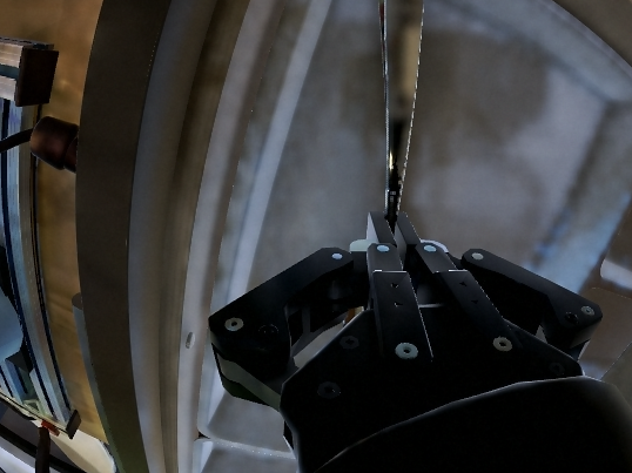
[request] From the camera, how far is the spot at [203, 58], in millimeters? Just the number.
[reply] 88
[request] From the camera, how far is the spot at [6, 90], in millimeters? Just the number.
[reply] 144
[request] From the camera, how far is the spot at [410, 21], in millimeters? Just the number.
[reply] 126
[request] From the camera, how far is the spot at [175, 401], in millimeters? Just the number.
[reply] 161
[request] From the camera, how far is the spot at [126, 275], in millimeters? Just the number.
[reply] 88
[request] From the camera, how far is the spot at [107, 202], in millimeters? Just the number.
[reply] 78
